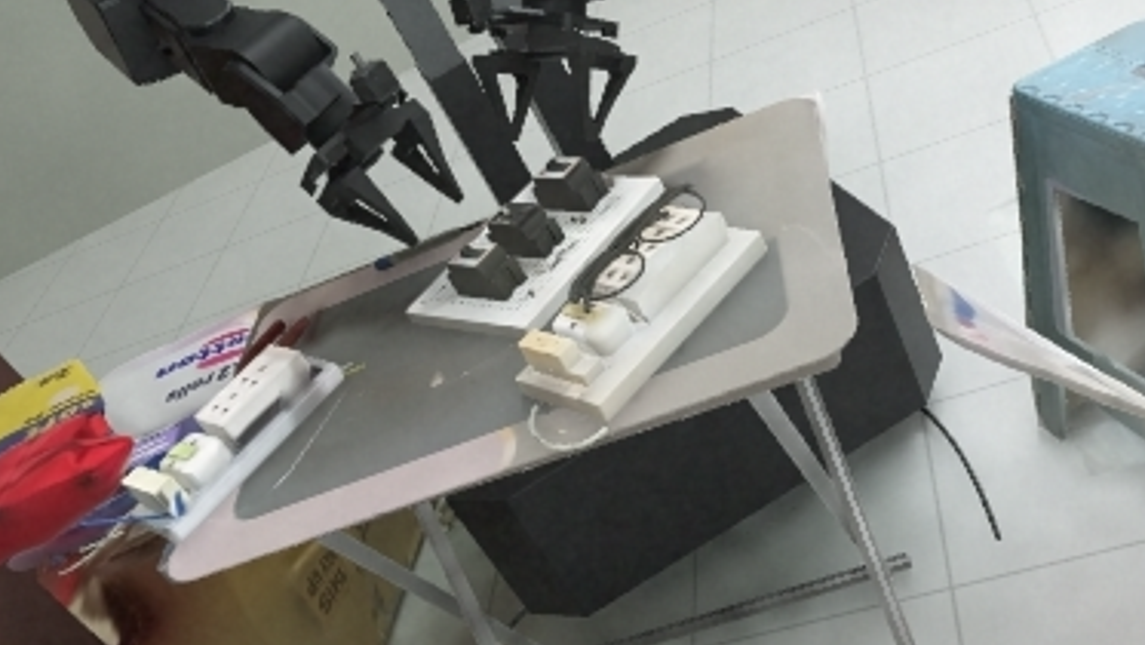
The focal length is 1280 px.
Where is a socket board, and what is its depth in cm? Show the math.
Location: (686, 284)
Opposite edges: (543, 402), (724, 221)
Size in the image = √((724 - 543)² + (402 - 221)²) = 256 px
Real size ≈ 19.7 cm
Distance from the camera = focal length × real size / size in the image = 1280 × 19.7 / 256 = 98.5 cm
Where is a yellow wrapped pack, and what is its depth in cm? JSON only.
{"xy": [72, 385], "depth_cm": 138.9}
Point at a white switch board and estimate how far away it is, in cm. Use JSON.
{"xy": [280, 376], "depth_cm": 109.5}
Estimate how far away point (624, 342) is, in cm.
95.4
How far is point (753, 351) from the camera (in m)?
0.914
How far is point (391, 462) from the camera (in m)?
1.002
